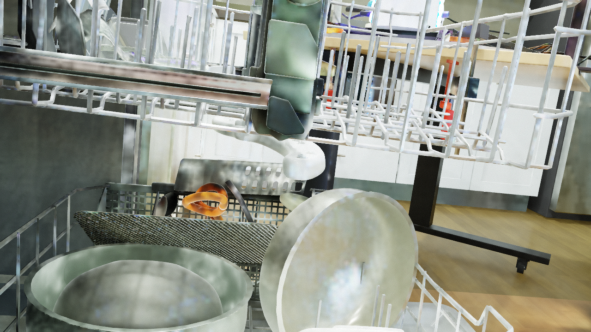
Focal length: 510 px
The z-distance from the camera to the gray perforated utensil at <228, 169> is 35.2 in.
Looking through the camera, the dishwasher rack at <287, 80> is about 15.4 in away.
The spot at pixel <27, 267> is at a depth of 26.0 in.
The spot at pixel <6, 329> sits 24.3 in from the camera.
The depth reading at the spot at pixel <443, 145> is 21.2 in.
